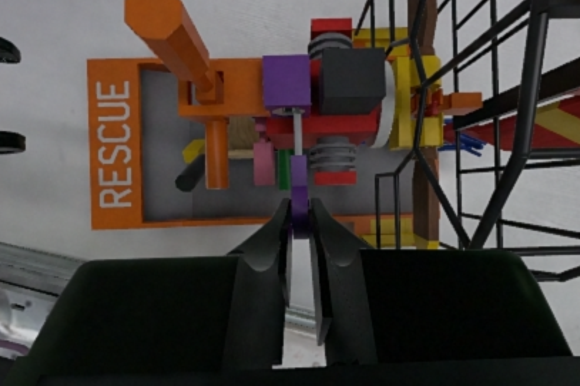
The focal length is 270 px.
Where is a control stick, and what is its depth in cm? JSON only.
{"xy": [194, 167], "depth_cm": 22.3}
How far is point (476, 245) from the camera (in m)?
0.100
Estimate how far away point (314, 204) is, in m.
0.130
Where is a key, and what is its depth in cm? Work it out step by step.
Position in the image: (297, 198)
Edge pixels: (296, 107), (300, 239)
Size in pixels = sqrt((300 - 296)**2 + (239 - 107)**2) = 132 px
True size ~ 6.7 cm
Depth = focal length * true size / size in pixels = 270 * 6.7 / 132 = 13.7 cm
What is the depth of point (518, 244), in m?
0.336
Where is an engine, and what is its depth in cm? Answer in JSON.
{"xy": [271, 90], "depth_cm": 13.6}
